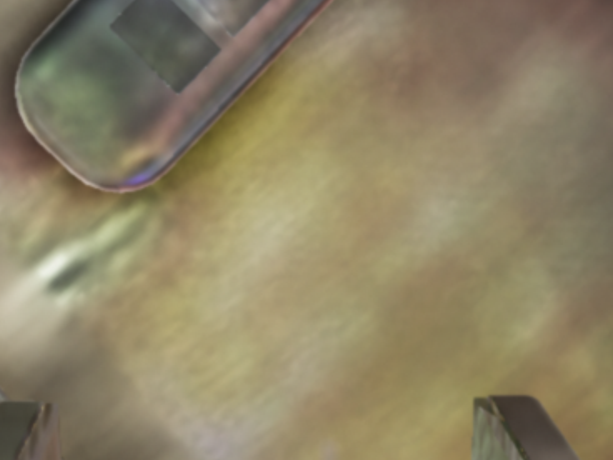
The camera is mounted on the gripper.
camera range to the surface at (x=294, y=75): 23 centimeters
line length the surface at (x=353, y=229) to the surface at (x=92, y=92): 6 centimeters
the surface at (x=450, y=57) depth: 23 centimeters
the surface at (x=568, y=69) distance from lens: 23 centimeters
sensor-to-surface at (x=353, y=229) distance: 23 centimeters
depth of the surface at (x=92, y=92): 21 centimeters
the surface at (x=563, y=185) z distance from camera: 23 centimeters
